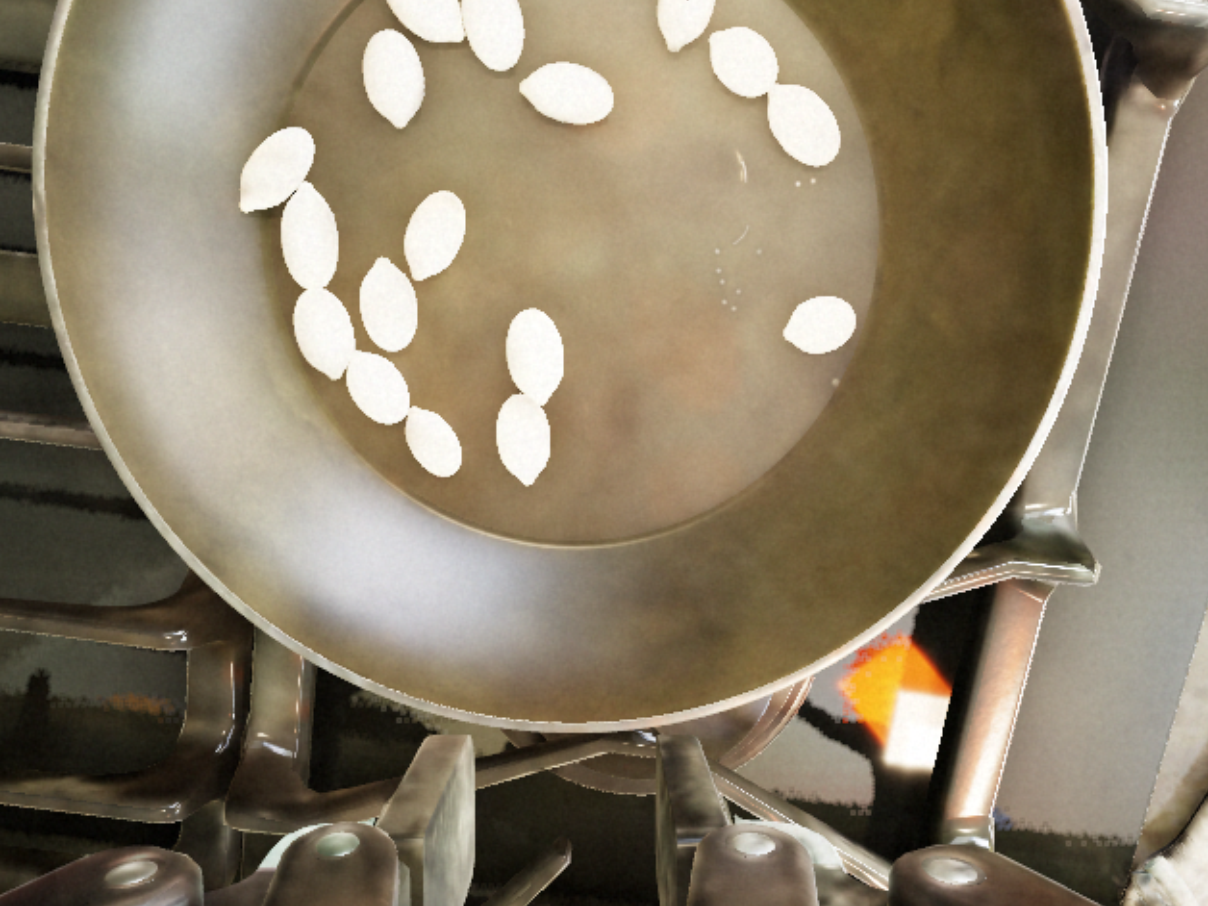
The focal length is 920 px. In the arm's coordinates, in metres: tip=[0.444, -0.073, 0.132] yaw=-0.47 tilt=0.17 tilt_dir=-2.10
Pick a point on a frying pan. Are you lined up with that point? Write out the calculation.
Frying pan: pixel (662, 560)
Going straight down, the gripper lands at: (575, 606)
Error right in the image ≈ 0.021 m
Error up in the image ≈ 0.010 m
Image right, in the arm's axes = (cos(yaw), sin(yaw)) = (cos(-0.47), sin(-0.47)) = (0.892, -0.453)
Image up, in the arm's axes = (-sin(yaw), cos(yaw)) = (0.453, 0.892)
Move = error right * image right + error up * image up = 0.021 * (0.892, -0.453) + 0.010 * (0.453, 0.892) = (0.023, -0.001) m
Goal = tip + move = (0.444, -0.073) + (0.023, -0.001) = (0.467, -0.074) m
Length of the move = sqrt(0.023^2 + (-0.001)^2) = 0.023 m
Lined up (within 0.02 m)? 0.023 >= 0.02, so no
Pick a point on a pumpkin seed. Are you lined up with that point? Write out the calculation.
Pumpkin seed: pixel (526, 366)
Going straight down, the gripper lands at: (575, 606)
Error right in the image ≈ -0.012 m
Error up in the image ≈ 0.056 m
Image right, in the arm's axes = (cos(yaw), sin(yaw)) = (cos(-0.47), sin(-0.47)) = (0.892, -0.453)
Image up, in the arm's axes = (-sin(yaw), cos(yaw)) = (0.453, 0.892)
Move = error right * image right + error up * image up = -0.012 * (0.892, -0.453) + 0.056 * (0.453, 0.892) = (0.015, 0.055) m
Goal = tip + move = (0.444, -0.073) + (0.015, 0.055) = (0.459, -0.018) m
Length of the move = sqrt(0.015^2 + 0.055^2) = 0.057 m
Lined up (within 0.02 m)? 0.057 >= 0.02, so no
